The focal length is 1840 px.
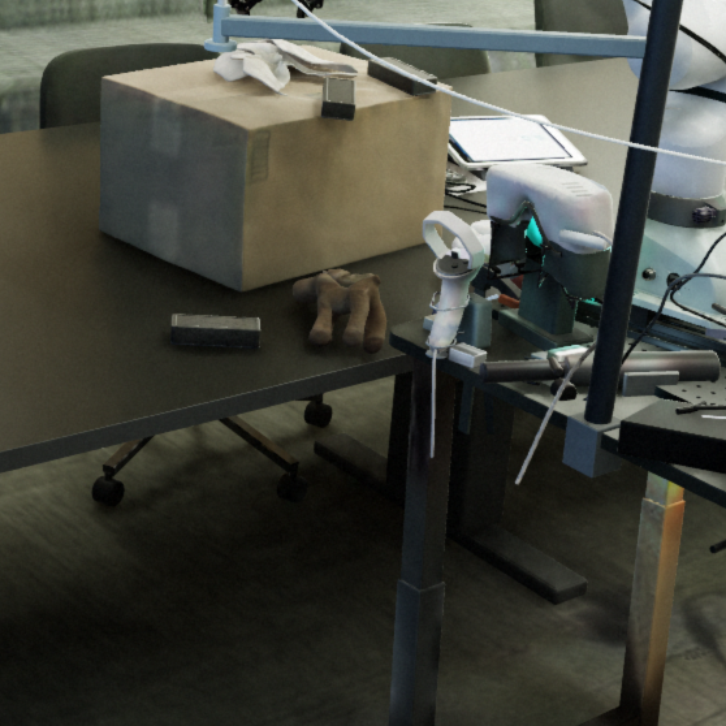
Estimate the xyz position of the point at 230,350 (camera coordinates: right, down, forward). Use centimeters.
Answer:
(-18.8, -1.8, 261.1)

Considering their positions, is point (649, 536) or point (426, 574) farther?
point (649, 536)

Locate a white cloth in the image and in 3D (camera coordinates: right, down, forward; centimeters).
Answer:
(256,57), at (-17.1, -49.3, 295.5)

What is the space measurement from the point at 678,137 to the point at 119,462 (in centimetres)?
171.4

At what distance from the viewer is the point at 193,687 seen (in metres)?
3.13

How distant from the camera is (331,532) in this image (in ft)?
12.06

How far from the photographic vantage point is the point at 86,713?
303.3cm

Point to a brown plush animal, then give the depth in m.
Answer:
(354, 295), 2.637 m

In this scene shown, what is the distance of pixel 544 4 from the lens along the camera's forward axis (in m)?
4.47

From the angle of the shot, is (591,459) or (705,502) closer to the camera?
(591,459)

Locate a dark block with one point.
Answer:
(206, 333)

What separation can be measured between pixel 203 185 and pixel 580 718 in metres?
1.12

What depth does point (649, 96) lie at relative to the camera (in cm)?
197.8

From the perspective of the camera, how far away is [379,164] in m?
2.96

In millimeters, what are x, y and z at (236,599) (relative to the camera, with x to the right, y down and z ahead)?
(-235, 437, 3409)

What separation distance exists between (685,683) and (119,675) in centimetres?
99.4

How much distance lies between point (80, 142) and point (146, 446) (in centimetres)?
76.8

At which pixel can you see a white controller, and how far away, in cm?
(469,255), 227.0 cm

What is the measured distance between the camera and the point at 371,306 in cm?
265.4

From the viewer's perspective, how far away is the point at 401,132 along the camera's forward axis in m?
2.97

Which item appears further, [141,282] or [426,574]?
[141,282]
